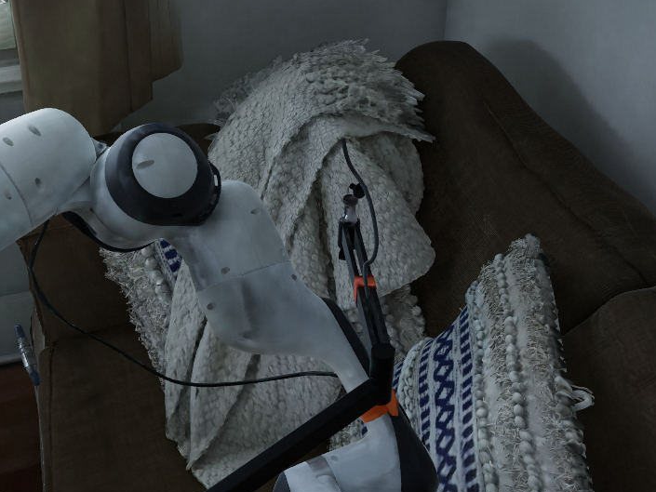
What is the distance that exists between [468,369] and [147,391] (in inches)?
24.10

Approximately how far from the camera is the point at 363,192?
3.876ft

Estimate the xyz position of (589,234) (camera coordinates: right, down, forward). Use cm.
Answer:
(37.5, -1.6, 165.2)

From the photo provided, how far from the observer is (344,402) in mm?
1031

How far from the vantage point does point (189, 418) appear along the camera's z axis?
181.7 cm

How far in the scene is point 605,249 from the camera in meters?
1.627

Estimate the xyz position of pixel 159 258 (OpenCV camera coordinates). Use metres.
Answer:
(-0.272, 0.020, 1.859)

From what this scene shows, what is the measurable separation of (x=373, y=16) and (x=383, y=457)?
141.4cm

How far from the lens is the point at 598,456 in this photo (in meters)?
1.451

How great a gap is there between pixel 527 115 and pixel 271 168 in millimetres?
437

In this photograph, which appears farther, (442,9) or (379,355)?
(442,9)

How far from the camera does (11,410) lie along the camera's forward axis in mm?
2513

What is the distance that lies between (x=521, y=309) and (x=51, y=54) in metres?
0.928

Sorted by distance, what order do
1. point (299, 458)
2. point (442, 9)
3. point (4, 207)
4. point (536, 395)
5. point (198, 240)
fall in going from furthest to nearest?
point (442, 9) → point (536, 395) → point (198, 240) → point (4, 207) → point (299, 458)

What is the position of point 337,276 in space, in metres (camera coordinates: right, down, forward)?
(0.014, 0.047, 1.766)

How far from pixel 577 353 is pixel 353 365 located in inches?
16.29

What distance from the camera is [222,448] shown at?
5.893 ft

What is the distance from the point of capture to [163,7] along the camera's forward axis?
209.8 cm

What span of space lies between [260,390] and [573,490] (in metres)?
0.631

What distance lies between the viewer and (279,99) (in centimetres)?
183.3

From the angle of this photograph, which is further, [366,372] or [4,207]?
[366,372]

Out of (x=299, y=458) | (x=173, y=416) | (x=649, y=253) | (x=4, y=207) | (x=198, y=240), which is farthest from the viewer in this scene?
(x=173, y=416)

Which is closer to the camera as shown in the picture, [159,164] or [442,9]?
[159,164]
